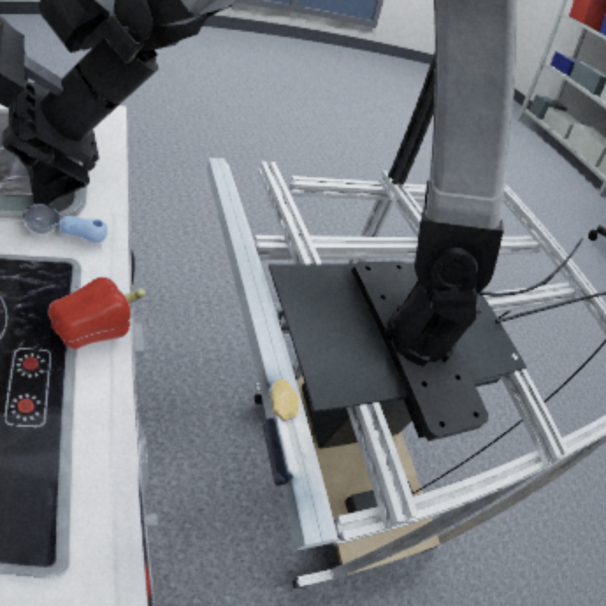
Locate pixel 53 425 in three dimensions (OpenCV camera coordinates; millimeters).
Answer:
(-163, 93, 285)

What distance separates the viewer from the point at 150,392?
102.2 centimetres

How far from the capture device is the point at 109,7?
299mm

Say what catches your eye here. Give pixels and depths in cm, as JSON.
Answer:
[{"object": "red capsicum", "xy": [86, 313], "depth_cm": 31.0}]

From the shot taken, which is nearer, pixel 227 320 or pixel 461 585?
pixel 461 585

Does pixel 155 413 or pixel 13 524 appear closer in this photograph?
pixel 13 524

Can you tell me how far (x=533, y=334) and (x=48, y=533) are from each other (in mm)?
1674

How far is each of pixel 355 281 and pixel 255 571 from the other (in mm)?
673

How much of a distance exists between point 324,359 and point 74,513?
0.758 feet

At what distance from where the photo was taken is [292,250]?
513 mm

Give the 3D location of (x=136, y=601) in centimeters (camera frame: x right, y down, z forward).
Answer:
(-8.2, 18.9, 23.7)

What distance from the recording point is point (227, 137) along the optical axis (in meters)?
1.89

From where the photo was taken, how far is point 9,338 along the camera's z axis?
31.2 cm

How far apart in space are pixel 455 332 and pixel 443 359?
0.137 ft

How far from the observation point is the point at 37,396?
11.55 inches

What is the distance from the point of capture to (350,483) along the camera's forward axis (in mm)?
941

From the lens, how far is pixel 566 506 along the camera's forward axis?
1.14 m

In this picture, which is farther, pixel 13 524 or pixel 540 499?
pixel 540 499
